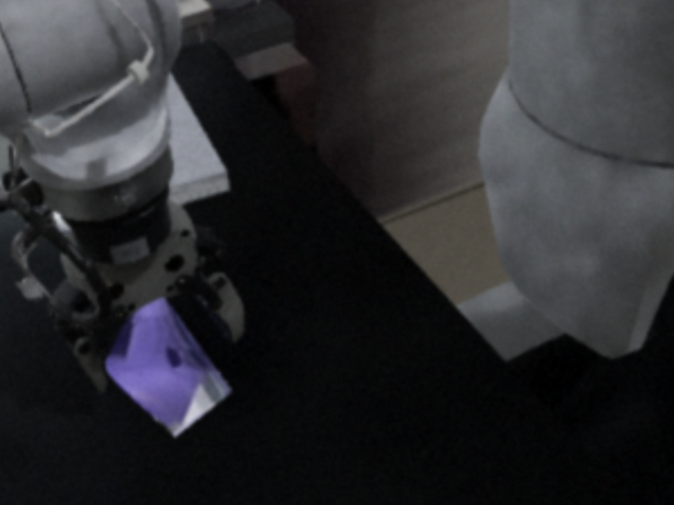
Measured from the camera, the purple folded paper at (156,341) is 57.4 centimetres away.
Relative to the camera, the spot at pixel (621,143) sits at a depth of 51.2 centimetres.
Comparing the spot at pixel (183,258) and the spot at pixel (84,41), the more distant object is the spot at pixel (183,258).
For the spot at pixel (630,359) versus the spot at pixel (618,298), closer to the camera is the spot at pixel (618,298).
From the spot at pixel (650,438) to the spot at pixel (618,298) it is 49.4 centimetres.
